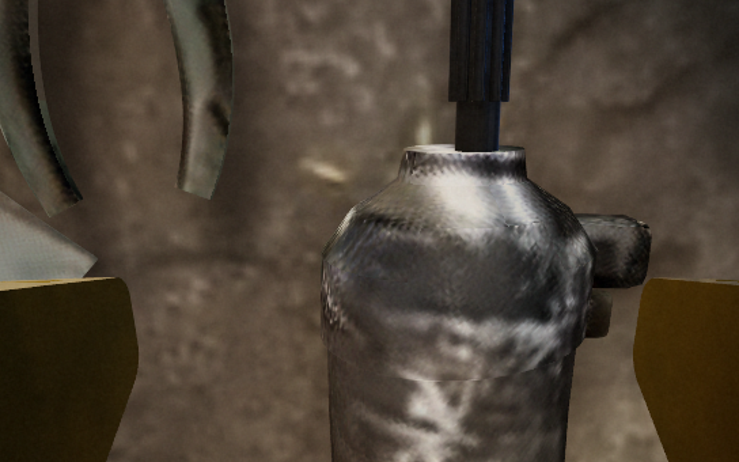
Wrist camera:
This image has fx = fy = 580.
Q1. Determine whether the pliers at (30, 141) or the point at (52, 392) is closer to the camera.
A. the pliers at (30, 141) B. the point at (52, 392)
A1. B

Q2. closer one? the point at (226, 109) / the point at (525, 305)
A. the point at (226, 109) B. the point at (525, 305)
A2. B

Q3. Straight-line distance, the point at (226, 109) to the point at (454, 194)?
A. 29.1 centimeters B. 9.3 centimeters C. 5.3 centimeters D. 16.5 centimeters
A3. C

